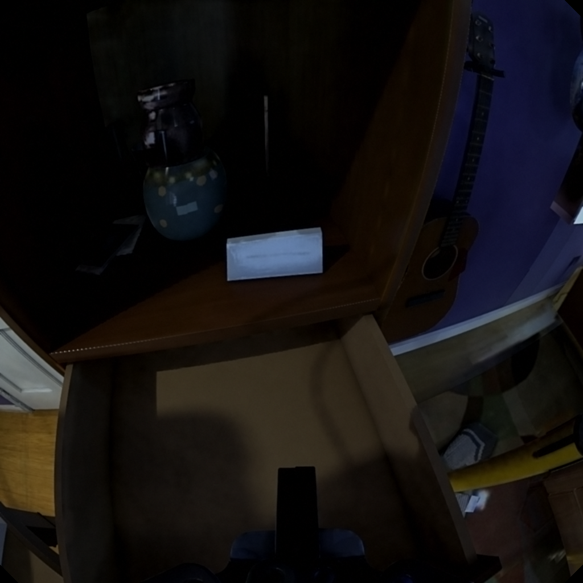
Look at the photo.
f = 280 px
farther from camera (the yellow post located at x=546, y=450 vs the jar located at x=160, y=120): yellow post
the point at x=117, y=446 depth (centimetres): 24.1
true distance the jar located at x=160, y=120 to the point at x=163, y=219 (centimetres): 10.2
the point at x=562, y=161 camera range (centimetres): 66.7
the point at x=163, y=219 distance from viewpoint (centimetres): 25.9
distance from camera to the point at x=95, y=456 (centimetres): 20.4
